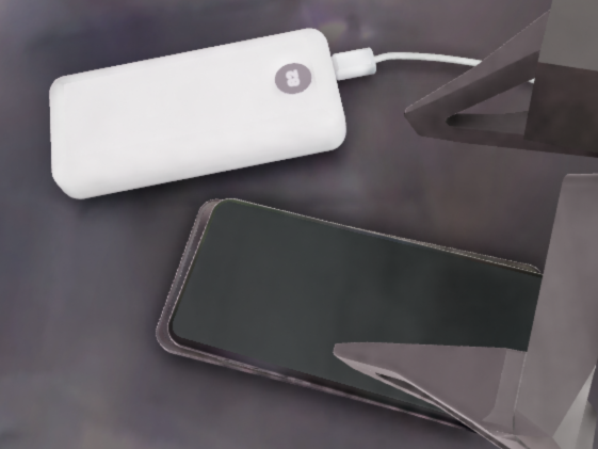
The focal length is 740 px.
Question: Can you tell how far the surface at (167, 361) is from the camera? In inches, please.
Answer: The depth of the surface at (167, 361) is 13.9 inches.

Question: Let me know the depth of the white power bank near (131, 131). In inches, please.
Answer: Along the camera's viewing axis, the white power bank near (131, 131) is 14.6 inches out.

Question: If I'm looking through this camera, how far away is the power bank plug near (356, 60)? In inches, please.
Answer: From the look of it, the power bank plug near (356, 60) is 15.4 inches from the camera.

